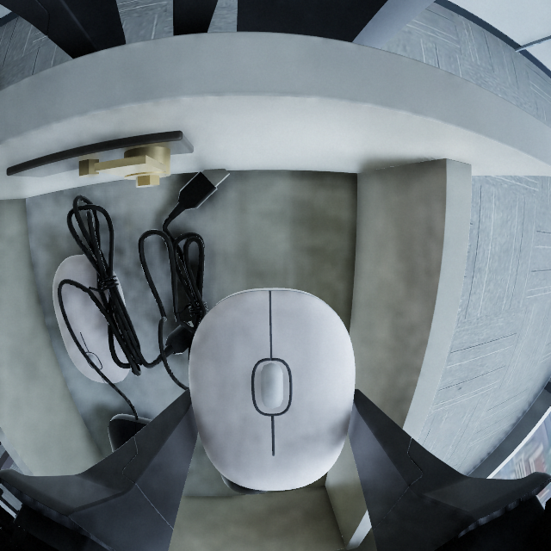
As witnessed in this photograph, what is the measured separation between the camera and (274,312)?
0.257 feet

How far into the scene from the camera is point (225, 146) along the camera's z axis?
0.091m

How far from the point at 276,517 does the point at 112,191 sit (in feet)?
1.123

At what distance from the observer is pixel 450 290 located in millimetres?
104

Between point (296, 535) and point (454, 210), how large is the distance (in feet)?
1.038

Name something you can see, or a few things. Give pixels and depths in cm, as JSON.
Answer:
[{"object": "black mouse cable", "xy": [124, 325], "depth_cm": 14.2}, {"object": "white mouse", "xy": [279, 375], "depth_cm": 7.5}]

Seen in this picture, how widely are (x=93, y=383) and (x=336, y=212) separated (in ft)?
0.781

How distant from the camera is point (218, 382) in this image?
0.254 ft

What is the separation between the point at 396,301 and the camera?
13.7cm

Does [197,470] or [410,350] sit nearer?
[410,350]

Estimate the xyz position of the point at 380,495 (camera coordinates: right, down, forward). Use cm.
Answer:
(3.2, 6.7, 6.1)

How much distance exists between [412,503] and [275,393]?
0.049 m

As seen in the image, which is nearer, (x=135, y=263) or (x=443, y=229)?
(x=443, y=229)

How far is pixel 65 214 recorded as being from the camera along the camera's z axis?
15.2 centimetres

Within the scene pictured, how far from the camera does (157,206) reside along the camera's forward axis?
162 mm

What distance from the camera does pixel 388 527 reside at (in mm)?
53

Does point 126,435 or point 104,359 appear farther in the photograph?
point 126,435

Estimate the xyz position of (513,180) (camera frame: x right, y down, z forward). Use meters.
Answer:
(0.939, -0.375, 0.756)
